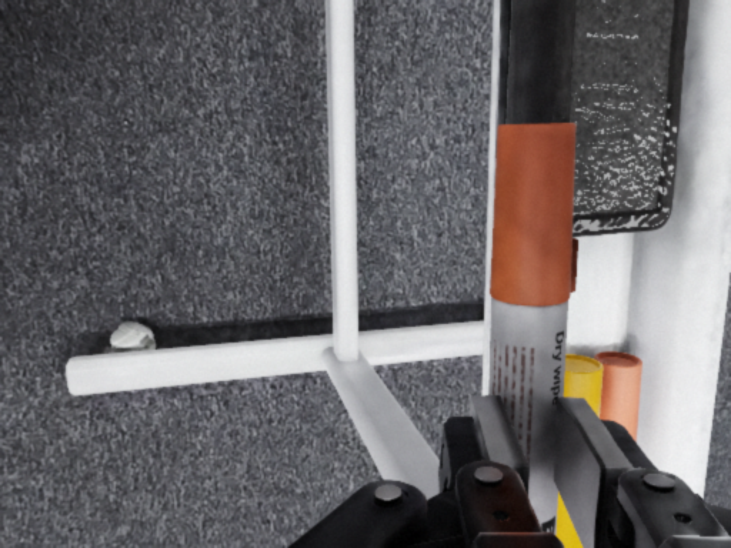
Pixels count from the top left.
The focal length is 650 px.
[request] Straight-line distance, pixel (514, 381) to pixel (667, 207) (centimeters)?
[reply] 10.8
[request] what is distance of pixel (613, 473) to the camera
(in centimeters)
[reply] 12.2
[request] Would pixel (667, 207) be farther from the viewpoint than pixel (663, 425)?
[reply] No.
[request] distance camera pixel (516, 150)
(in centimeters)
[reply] 14.3
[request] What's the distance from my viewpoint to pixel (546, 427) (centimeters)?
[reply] 15.5
